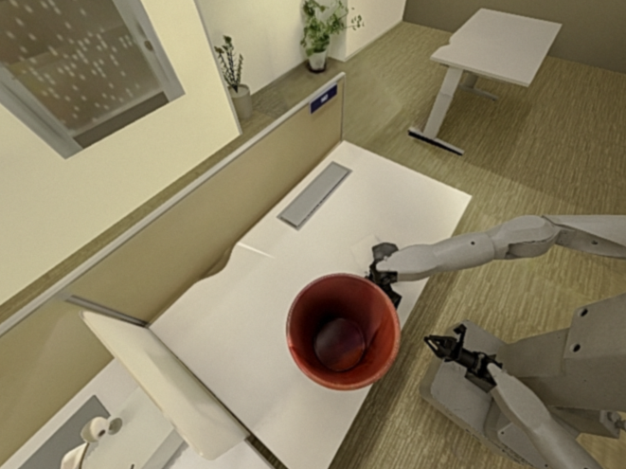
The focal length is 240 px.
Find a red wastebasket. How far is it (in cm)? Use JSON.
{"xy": [342, 327], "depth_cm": 91.7}
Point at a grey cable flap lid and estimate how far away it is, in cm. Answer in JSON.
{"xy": [324, 188], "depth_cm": 128.5}
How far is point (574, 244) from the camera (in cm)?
66.6
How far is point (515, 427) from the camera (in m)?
1.05
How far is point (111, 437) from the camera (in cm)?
63.4
